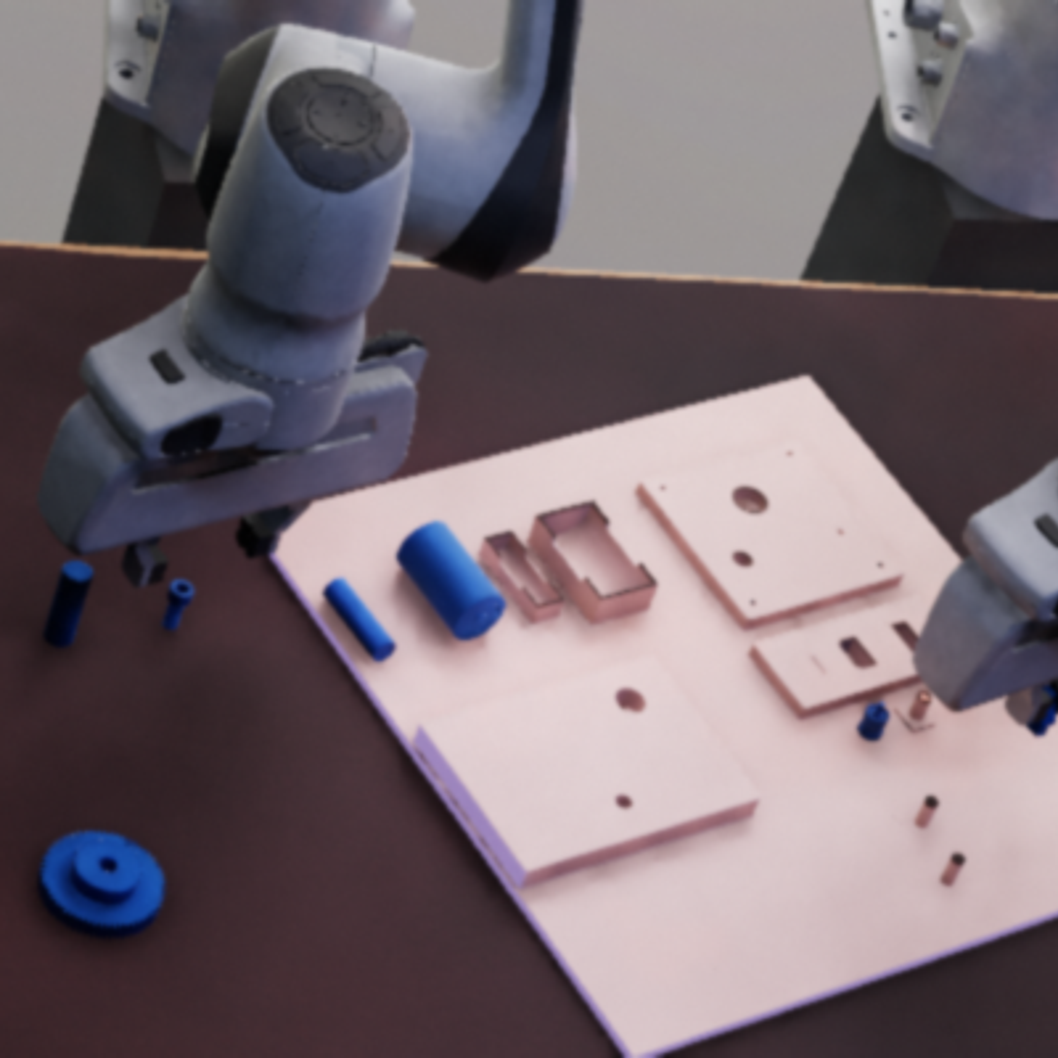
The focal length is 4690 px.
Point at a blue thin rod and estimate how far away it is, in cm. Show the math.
Location: (342, 588)
Opposite edges: (330, 582), (388, 657)
Size in pixels = sqrt((388 - 330)^2 + (657 - 582)^2) = 95 px
True size: about 5.2 cm
Distance from the camera = focal length * true size / size in pixels = 4690 * 5.2 / 95 = 256.7 cm
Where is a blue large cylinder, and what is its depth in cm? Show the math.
Location: (472, 596)
Opposite edges: (413, 532), (489, 630)
Size in pixels = sqrt((489 - 413)^2 + (630 - 532)^2) = 124 px
True size: about 6.6 cm
Distance from the camera = focal length * true size / size in pixels = 4690 * 6.6 / 124 = 249.6 cm
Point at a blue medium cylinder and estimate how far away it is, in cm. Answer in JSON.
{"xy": [67, 596], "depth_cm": 237.9}
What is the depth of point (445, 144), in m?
2.27
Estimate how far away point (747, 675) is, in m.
2.51
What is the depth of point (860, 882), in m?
2.42
